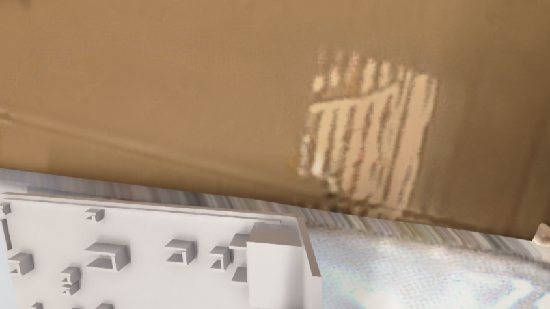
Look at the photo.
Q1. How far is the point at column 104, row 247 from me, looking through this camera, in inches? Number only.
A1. 7.3

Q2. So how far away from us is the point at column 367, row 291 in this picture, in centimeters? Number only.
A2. 18.1

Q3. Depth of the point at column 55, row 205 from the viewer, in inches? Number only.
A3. 7.6

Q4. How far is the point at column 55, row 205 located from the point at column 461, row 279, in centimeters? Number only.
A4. 16.4

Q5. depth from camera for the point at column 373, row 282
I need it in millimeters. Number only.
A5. 179

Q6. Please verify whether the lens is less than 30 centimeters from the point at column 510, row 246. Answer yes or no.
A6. Yes.

